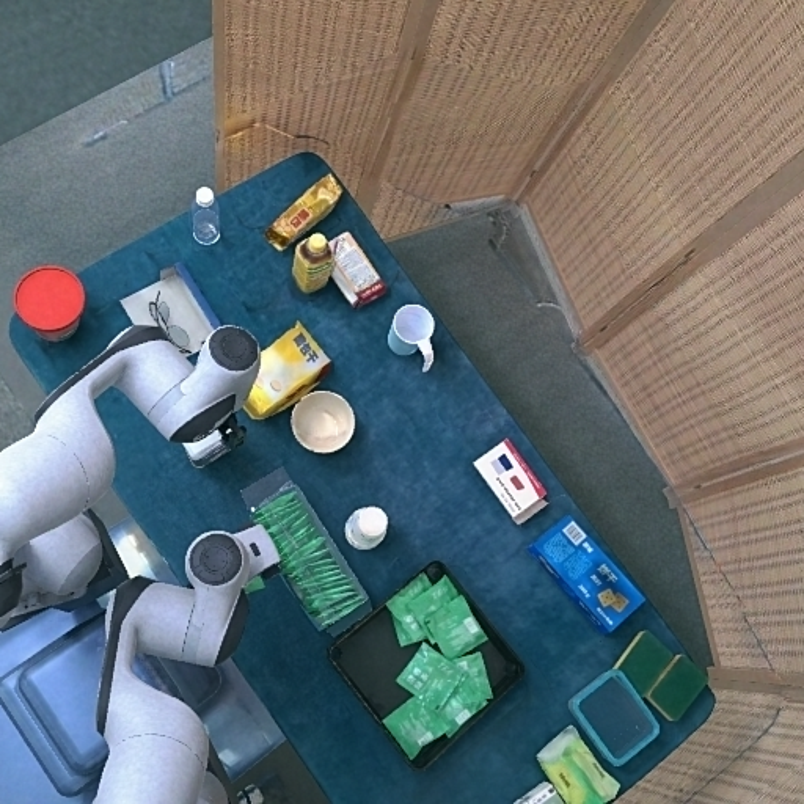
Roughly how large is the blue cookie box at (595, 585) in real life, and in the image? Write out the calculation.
Physical span ≈ 21.6 cm
Endpoints: (547, 530), (624, 618)
Span in the image = √((624 − 547)² + (618 − 530)²) = 117 px
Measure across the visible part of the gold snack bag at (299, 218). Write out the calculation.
Physical span ≈ 17.8 cm
Endpoints: (274, 244), (337, 182)
Span in the image = √((337 − 274)² + (244 − 182)²) = 88 px
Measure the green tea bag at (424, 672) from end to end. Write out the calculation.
Physical span ≈ 9.2 cm
Endpoints: (410, 662), (452, 691)
Span in the image = √((452 − 410)² + (691 − 662)²) = 51 px
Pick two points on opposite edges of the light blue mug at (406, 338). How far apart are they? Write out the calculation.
Physical span ≈ 7.8 cm
Endpoints: (388, 338), (428, 338)
Span in the image = 428 − 388 = 40 px
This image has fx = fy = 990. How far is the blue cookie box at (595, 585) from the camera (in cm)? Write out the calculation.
Distance = focal length × physical span ÷ span in the image = 990 × 21.6 ÷ 117 = 182.8 cm
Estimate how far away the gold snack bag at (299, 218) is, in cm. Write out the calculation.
Distance = focal length × physical span ÷ span in the image = 990 × 17.8 ÷ 88 = 200.2 cm
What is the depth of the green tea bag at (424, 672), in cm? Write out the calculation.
Distance = focal length × physical span ÷ span in the image = 990 × 9.2 ÷ 51 = 178.6 cm
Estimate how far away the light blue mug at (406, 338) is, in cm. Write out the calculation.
Distance = focal length × physical span ÷ span in the image = 990 × 7.8 ÷ 40 = 193.1 cm
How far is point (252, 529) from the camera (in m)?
1.471
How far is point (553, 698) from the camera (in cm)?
185.2
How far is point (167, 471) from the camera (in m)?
1.835
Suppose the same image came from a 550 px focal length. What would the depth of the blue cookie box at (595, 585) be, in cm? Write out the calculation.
Distance = focal length × physical span ÷ span in the image = 550 × 21.6 ÷ 117 = 101.5 cm
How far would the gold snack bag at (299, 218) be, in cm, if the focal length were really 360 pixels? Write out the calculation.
Distance = focal length × physical span ÷ span in the image = 360 × 17.8 ÷ 88 = 72.8 cm
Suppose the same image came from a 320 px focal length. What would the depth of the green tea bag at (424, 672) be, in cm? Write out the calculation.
Distance = focal length × physical span ÷ span in the image = 320 × 9.2 ÷ 51 = 57.7 cm
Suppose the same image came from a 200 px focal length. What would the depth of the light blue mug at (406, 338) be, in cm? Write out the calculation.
Distance = focal length × physical span ÷ span in the image = 200 × 7.8 ÷ 40 = 39.0 cm
